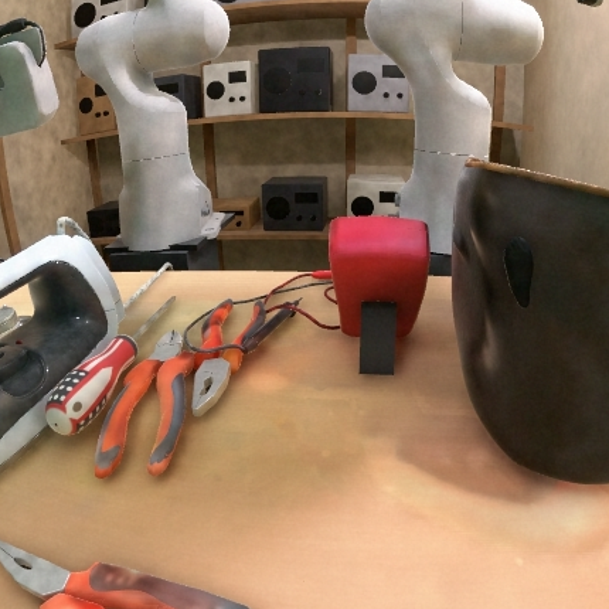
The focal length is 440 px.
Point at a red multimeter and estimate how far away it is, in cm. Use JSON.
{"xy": [387, 274], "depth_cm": 29.8}
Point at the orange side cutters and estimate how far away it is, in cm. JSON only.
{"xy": [114, 424], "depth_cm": 26.0}
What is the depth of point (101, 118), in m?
1.451
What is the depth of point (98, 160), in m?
1.741
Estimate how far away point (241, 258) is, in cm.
194.8
